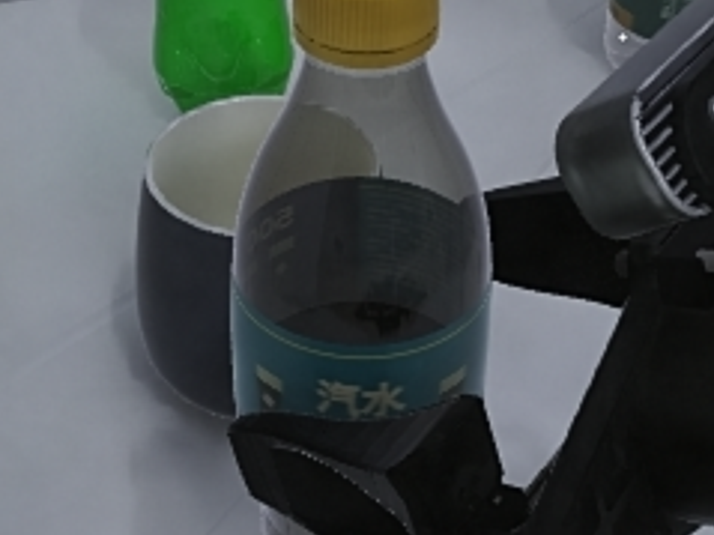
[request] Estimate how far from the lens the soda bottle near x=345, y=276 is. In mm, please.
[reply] I'd say 341 mm.
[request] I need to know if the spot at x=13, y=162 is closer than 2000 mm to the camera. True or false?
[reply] True
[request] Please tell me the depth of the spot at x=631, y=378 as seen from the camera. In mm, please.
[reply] I'd say 305 mm.
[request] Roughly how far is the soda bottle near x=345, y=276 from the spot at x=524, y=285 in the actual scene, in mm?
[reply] I get 87 mm.
